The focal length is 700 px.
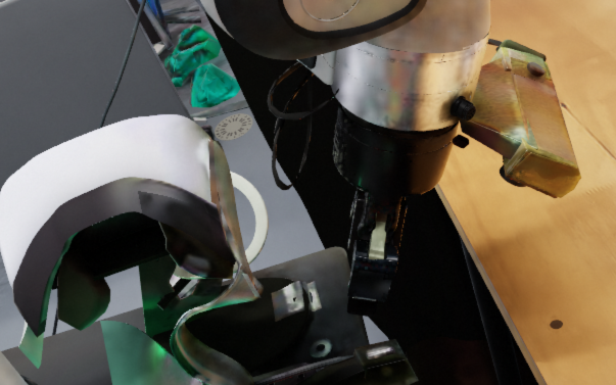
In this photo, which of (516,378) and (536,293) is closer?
(536,293)

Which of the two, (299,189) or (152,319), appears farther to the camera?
(299,189)

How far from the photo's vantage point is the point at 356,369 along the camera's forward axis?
1.666 feet

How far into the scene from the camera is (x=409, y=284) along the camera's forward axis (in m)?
1.430

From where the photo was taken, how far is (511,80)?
462mm

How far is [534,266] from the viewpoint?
56.8cm

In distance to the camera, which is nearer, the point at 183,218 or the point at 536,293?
the point at 183,218

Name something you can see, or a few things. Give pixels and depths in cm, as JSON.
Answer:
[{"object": "white curved shell", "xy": [133, 162], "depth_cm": 47.2}]

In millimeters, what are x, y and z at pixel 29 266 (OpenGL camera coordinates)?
(-191, -50, -466)

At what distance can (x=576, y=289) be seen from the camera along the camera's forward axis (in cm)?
53.7

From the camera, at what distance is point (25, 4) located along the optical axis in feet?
7.129

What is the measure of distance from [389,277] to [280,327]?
191mm

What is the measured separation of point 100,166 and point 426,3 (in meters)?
0.241

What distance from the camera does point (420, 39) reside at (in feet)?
1.249

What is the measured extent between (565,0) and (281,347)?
1.915 ft

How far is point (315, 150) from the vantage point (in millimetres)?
1256

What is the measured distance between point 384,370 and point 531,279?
0.143 metres

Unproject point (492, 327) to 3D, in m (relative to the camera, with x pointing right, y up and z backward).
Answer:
(0.307, -0.226, -1.201)
